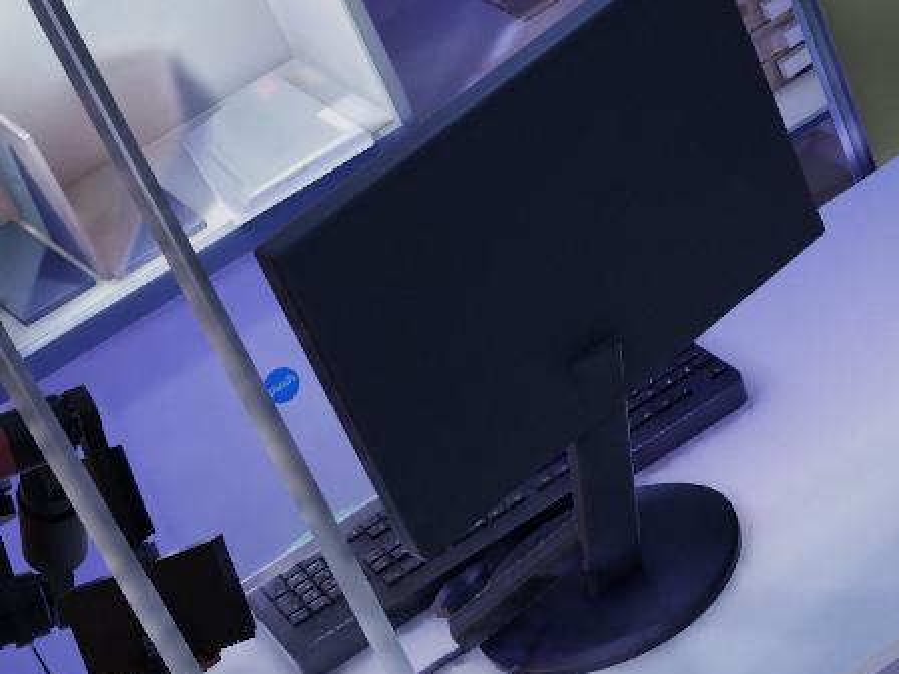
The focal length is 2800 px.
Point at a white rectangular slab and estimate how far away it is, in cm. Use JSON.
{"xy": [308, 135], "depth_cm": 373.0}
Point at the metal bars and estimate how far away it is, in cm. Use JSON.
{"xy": [251, 392], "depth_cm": 203.0}
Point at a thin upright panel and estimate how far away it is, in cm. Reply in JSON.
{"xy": [25, 159], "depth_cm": 359.3}
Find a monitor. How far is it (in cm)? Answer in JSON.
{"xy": [526, 283], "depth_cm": 212.3}
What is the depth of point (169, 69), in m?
3.930
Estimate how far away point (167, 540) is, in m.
3.725
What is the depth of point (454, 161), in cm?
206.1
